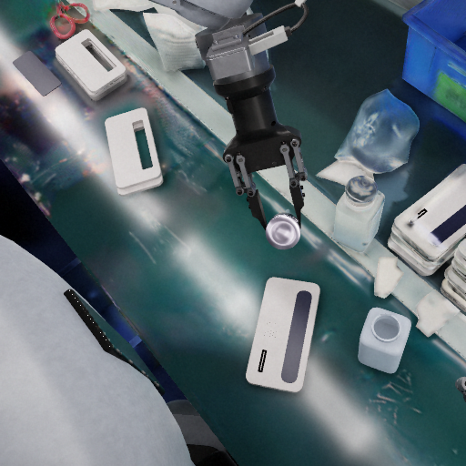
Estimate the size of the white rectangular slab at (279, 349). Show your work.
Real size ≈ 16.0 cm
Opposite edges: (272, 388), (294, 280)
Apparent size = √((294 - 272)² + (388 - 280)²) = 110 px
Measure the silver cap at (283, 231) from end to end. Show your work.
Real size ≈ 4.5 cm
Opposite edges: (275, 214), (291, 247)
Apparent size = √((291 - 275)² + (247 - 214)²) = 37 px
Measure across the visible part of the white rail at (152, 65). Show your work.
Real size ≈ 4.4 cm
Opposite edges: (146, 72), (161, 56)
Apparent size = √((161 - 146)² + (72 - 56)²) = 22 px
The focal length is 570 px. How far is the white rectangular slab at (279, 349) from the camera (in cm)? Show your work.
Distance = focal length · real size / apparent size = 570 · 16.0 / 110 = 82.9 cm
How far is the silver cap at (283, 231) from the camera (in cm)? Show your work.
Distance = focal length · real size / apparent size = 570 · 4.5 / 37 = 69.3 cm
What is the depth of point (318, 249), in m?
0.871
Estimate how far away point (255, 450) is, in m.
0.750
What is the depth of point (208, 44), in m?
0.590
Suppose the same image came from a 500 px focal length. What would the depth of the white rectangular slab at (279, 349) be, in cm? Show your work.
Distance = focal length · real size / apparent size = 500 · 16.0 / 110 = 72.7 cm
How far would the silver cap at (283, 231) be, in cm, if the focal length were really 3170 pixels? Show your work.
Distance = focal length · real size / apparent size = 3170 · 4.5 / 37 = 385.5 cm
